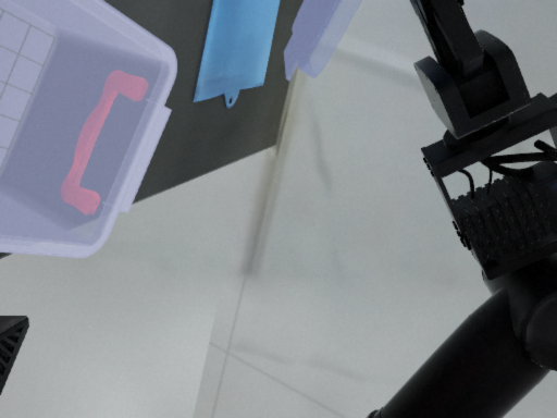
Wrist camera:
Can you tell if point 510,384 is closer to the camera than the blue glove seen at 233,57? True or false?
True
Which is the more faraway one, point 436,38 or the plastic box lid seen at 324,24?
Point 436,38
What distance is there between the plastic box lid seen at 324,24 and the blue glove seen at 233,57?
About 32.8 cm
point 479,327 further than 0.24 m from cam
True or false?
True
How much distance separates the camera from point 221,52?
About 61.2 cm
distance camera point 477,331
About 54.4 cm
